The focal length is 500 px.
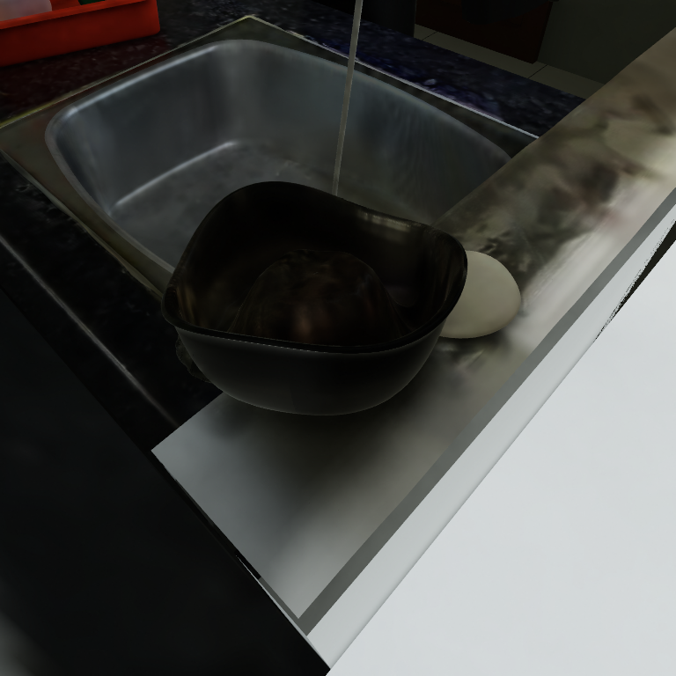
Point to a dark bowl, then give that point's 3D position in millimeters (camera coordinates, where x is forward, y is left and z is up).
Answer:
[275, 296], at (181, 23, 15)

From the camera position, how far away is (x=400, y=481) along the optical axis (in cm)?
18.9

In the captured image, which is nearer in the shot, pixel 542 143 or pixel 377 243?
pixel 377 243

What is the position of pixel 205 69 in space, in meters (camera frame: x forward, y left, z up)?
(0.797, 0.211, 0.429)

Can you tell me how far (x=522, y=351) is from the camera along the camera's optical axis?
22.2 centimetres

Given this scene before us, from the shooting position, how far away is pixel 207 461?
0.196 m

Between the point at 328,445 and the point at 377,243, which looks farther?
the point at 377,243

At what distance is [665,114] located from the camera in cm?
32.8

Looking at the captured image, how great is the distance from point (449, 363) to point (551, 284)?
0.239ft

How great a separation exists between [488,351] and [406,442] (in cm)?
5.8

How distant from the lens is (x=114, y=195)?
0.799 meters

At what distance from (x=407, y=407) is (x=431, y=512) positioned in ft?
0.877

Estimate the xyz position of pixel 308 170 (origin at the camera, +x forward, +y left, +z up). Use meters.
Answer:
(0.860, 0.051, 0.289)

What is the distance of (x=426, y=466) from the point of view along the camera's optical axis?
7.55 inches

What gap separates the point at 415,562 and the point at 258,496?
495 mm

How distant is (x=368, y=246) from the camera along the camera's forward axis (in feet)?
0.750

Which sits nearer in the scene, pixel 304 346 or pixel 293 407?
pixel 304 346

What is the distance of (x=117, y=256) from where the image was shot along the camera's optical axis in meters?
0.503
